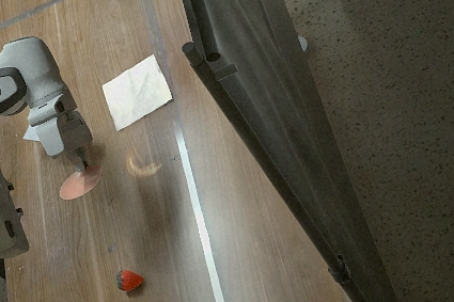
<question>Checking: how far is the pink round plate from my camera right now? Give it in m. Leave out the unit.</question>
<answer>2.03</answer>
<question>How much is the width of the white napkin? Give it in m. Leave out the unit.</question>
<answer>0.15</answer>
